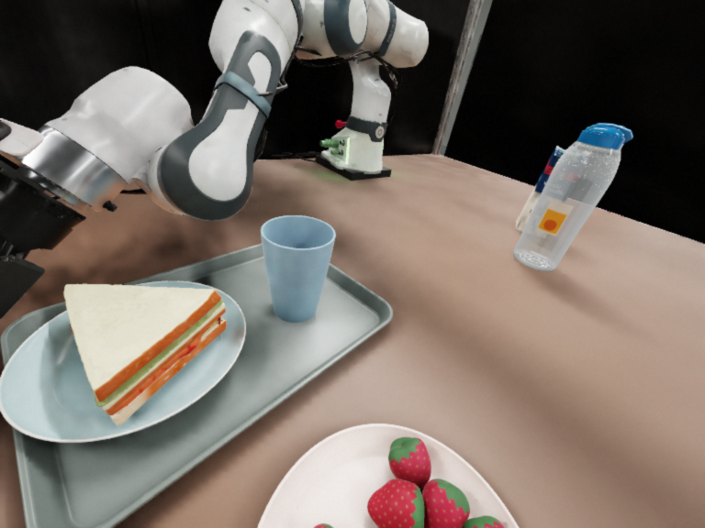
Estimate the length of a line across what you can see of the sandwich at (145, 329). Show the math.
Actual span ≈ 10.3 cm
Endpoints: (145, 287), (145, 402)
Span in the image = 402 - 287 = 115 px
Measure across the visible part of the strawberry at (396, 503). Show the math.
Actual span ≈ 3.9 cm
Endpoints: (368, 503), (423, 503)
Span in the image = 423 - 368 = 55 px
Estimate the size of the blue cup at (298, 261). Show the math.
Actual span ≈ 13.0 cm
Endpoints: (298, 215), (298, 322)
Span in the image = 322 - 215 = 107 px
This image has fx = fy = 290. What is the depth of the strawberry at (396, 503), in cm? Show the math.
Depth = focal length * actual span / span in the image = 290 * 3.9 / 55 = 20.6 cm
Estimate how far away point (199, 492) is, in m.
0.211
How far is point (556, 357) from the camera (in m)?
0.378
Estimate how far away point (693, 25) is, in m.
0.810
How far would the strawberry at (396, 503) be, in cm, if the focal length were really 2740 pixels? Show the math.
Depth = focal length * actual span / span in the image = 2740 * 3.9 / 55 = 194.3 cm
